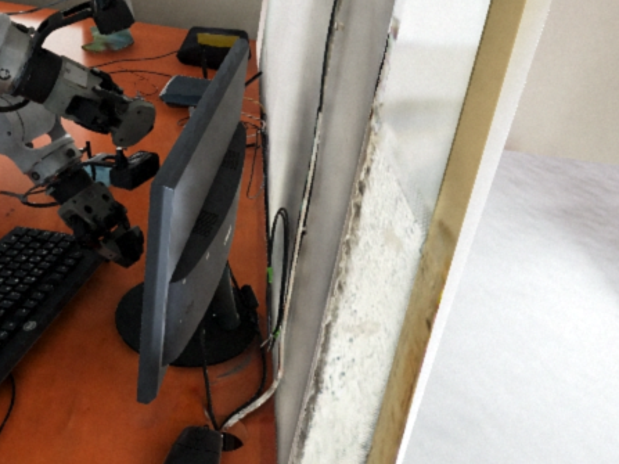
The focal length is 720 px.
farther from viewpoint the spot at pixel (63, 4) vs the black monitor at (204, 177) = the spot at pixel (63, 4)
camera-to-spot at pixel (493, 344) distance = 235.3 cm
camera range gap the spot at pixel (287, 143) over the spot at pixel (323, 245) = 43.0 cm
